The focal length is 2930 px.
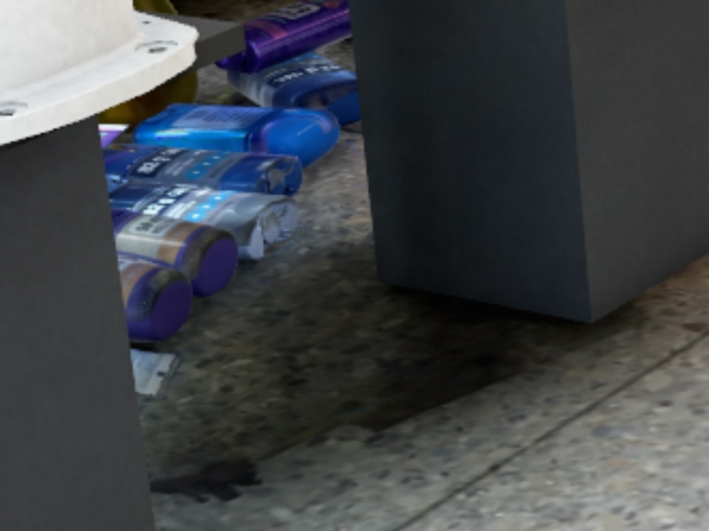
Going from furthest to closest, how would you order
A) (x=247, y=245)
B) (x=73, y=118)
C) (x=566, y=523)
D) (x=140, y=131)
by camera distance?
(x=140, y=131) > (x=247, y=245) > (x=566, y=523) > (x=73, y=118)

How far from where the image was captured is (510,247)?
1.504 metres

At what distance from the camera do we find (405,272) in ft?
5.112

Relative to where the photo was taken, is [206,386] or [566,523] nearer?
[566,523]

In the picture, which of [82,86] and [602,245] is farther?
[602,245]

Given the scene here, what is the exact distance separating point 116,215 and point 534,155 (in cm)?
26.5

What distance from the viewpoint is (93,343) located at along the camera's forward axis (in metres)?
1.207

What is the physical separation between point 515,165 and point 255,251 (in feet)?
0.678

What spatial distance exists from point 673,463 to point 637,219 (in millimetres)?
205

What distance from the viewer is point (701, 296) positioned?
4.951ft

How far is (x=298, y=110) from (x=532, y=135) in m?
0.342

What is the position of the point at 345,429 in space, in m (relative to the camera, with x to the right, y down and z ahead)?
(-0.004, 0.079, 1.414)

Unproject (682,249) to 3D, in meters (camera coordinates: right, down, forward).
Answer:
(0.172, -0.008, 1.541)

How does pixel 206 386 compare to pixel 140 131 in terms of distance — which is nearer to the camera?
pixel 206 386

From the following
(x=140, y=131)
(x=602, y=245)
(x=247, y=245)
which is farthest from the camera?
(x=140, y=131)

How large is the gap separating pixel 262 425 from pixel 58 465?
0.242 metres

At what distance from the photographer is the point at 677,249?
1.538m

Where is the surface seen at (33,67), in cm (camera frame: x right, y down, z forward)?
(-11.7, -7.2, 107.0)

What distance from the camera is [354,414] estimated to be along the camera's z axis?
1429mm

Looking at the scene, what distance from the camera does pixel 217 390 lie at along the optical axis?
1478mm

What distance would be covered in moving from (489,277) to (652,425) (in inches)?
6.92

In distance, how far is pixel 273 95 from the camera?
6.051 feet

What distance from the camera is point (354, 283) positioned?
1.588 meters
